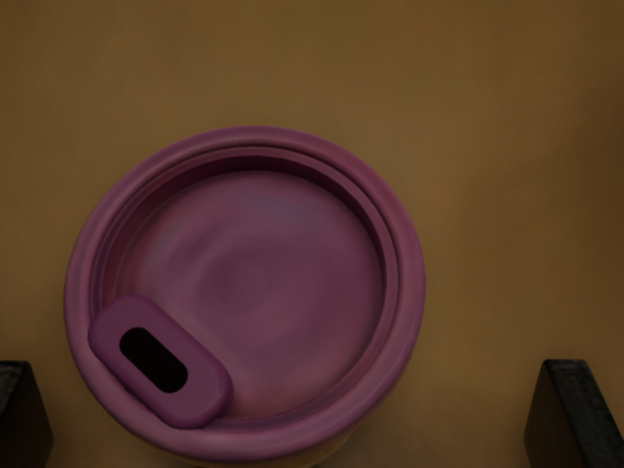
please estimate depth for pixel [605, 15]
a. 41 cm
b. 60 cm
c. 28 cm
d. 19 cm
d.

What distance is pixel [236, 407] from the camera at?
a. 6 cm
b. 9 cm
b.

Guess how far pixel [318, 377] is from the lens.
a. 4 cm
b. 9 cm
b.

